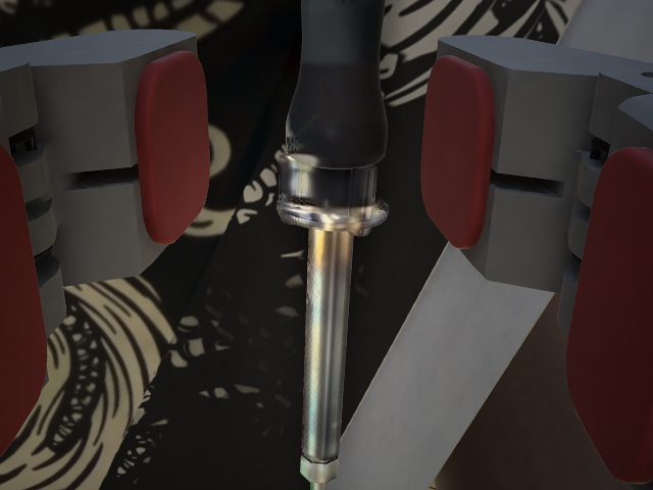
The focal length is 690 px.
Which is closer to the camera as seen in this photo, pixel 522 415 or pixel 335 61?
pixel 335 61

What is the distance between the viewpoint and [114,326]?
0.634 ft

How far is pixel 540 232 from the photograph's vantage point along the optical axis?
0.351 ft

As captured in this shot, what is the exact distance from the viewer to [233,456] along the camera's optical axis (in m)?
0.21

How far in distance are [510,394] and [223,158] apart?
34.6 centimetres

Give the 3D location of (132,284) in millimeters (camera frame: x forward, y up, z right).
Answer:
(187, -11, -53)

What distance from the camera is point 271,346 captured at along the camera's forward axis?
196mm

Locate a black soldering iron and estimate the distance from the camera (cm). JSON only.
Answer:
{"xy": [345, 132], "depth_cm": 14.5}

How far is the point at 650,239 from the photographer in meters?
0.06

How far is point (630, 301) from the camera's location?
64mm

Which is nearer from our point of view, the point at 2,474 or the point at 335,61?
the point at 335,61

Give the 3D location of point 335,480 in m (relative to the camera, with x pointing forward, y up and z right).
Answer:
(0.220, -0.075, 0.003)

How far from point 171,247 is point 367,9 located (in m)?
0.08

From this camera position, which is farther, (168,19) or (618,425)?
(168,19)

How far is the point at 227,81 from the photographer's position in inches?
6.44

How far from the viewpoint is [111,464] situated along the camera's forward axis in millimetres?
215

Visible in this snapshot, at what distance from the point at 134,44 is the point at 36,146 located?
0.103 feet
